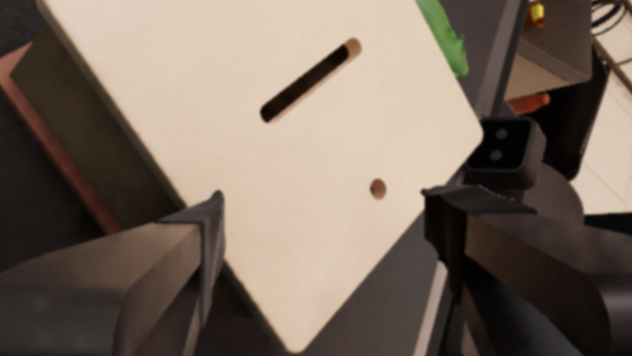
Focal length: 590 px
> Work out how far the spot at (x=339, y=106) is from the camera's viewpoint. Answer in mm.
234 mm
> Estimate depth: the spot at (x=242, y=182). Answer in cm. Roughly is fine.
20 cm
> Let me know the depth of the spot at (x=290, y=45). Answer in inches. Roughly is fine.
9 in
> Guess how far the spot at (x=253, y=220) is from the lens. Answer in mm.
205 mm
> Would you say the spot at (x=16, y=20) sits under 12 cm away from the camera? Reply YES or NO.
NO
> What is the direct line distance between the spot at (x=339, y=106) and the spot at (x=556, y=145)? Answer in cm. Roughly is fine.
154 cm
